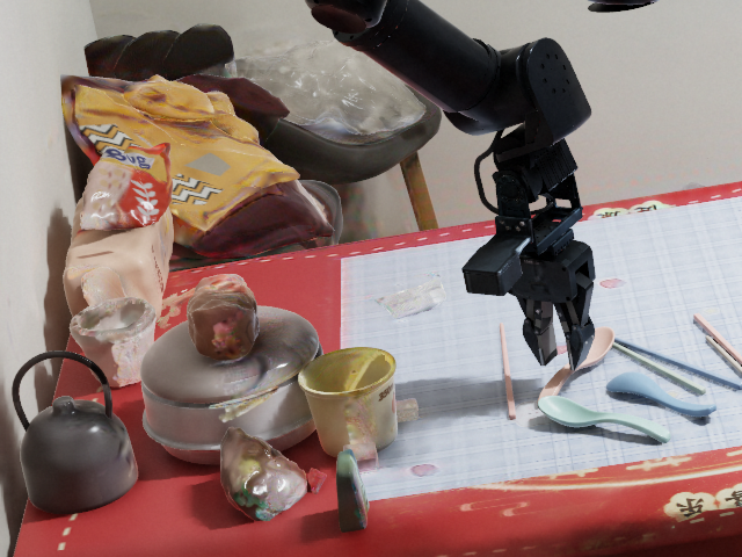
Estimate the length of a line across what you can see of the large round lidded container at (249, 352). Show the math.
Physical size ≈ 19.4 cm
Edge pixels: (140, 373), (318, 339)
Size in the image = sqrt((318 - 140)^2 + (373 - 339)^2) = 181 px
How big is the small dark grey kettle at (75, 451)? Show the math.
Physical size ≈ 17.0 cm
Edge pixels: (50, 351), (90, 510)
Size in the image = sqrt((90 - 50)^2 + (510 - 351)^2) = 164 px
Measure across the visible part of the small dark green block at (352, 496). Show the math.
Physical size ≈ 8.1 cm
Edge pixels: (349, 449), (355, 531)
Size in the image = sqrt((355 - 349)^2 + (531 - 449)^2) = 82 px
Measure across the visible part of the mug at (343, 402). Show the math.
Physical size ≈ 9.0 cm
Edge pixels: (309, 407), (395, 395)
Size in the image = sqrt((395 - 309)^2 + (407 - 395)^2) = 87 px
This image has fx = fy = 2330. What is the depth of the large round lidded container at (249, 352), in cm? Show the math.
Depth = focal length * physical size / size in the image = 2330 * 19.4 / 181 = 249.7 cm
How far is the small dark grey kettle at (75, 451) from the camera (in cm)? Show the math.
Depth = focal length * physical size / size in the image = 2330 * 17.0 / 164 = 241.5 cm
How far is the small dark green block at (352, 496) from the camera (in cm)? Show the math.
Depth = focal length * physical size / size in the image = 2330 * 8.1 / 82 = 230.2 cm
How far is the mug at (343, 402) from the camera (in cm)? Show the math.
Depth = focal length * physical size / size in the image = 2330 * 9.0 / 87 = 241.0 cm
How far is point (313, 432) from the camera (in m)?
2.508
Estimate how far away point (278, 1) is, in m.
3.587
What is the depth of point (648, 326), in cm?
260.3
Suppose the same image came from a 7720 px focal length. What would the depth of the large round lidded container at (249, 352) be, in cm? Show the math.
Depth = focal length * physical size / size in the image = 7720 * 19.4 / 181 = 827.4 cm
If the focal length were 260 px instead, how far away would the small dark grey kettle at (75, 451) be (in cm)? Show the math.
Depth = focal length * physical size / size in the image = 260 * 17.0 / 164 = 27.0 cm
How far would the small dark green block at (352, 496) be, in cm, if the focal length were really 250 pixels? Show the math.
Depth = focal length * physical size / size in the image = 250 * 8.1 / 82 = 24.7 cm
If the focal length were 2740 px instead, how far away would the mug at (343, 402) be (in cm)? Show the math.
Depth = focal length * physical size / size in the image = 2740 * 9.0 / 87 = 283.4 cm
